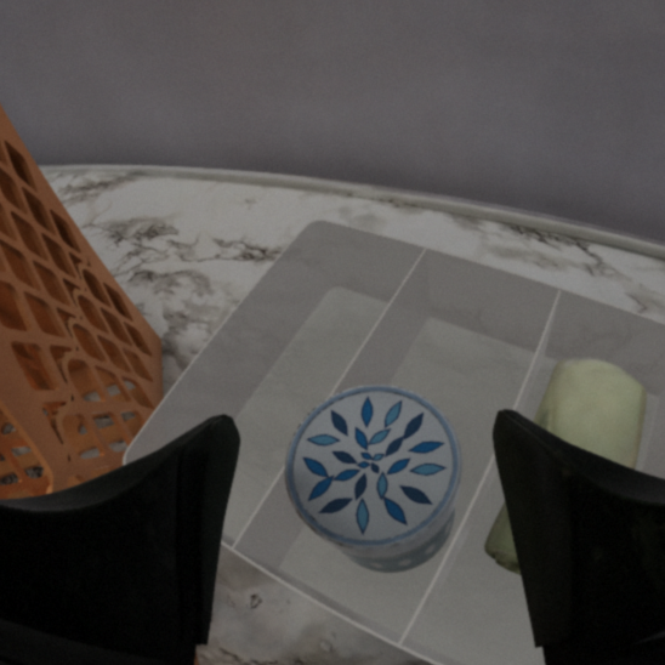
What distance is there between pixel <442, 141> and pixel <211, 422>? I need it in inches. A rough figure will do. 11 in
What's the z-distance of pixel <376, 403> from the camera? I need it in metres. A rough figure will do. 0.18 m
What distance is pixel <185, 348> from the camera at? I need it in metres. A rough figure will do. 0.31 m
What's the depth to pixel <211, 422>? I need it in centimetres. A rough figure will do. 13 cm
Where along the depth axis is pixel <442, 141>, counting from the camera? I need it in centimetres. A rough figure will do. 32 cm
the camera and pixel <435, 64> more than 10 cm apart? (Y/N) Y
